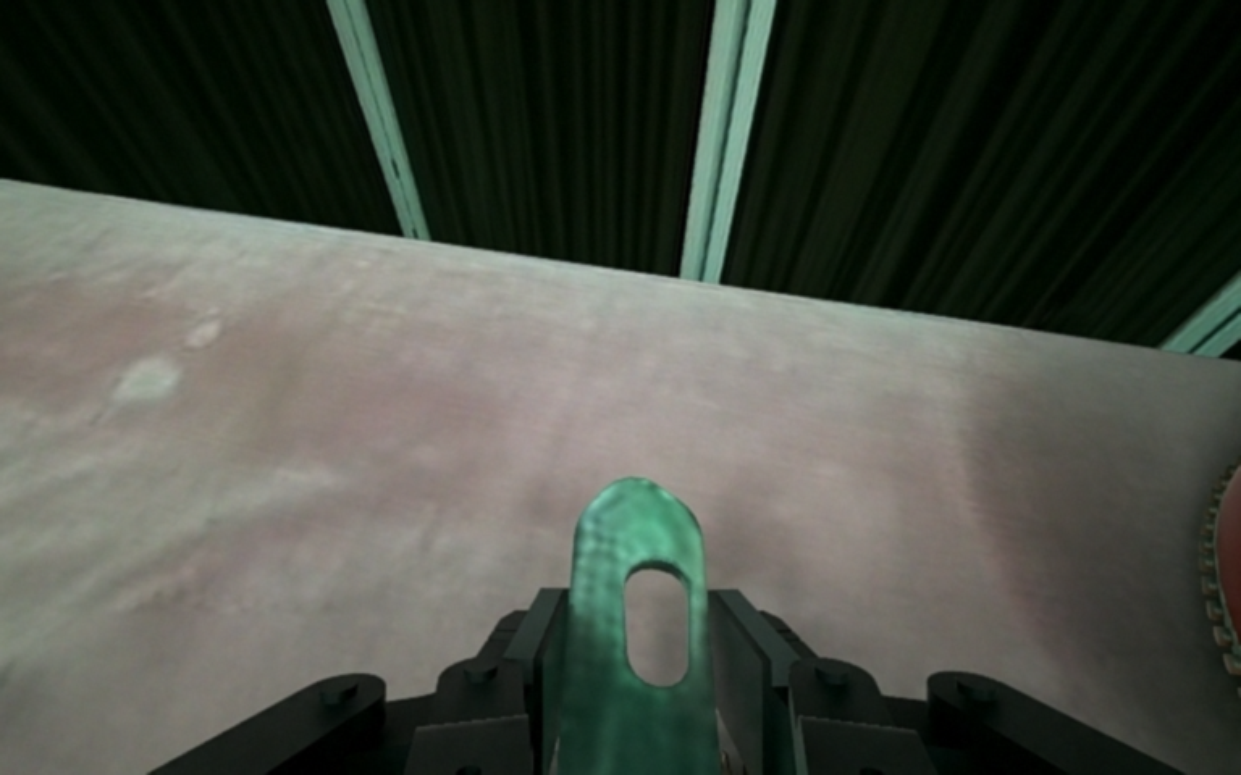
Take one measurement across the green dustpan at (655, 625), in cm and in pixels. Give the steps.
Physical size ≈ 2.8 cm
Edge pixels: (567, 625), (709, 625)
Apparent size = 709 − 567 = 142 px
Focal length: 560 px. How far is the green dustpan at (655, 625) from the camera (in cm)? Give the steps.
Distance = focal length × physical size / apparent size = 560 × 2.8 / 142 = 11.0 cm
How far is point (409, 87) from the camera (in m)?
0.83
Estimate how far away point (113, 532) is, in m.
0.19
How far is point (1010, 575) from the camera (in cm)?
19.1
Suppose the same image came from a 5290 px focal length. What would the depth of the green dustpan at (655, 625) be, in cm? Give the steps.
Distance = focal length × physical size / apparent size = 5290 × 2.8 / 142 = 104.3 cm
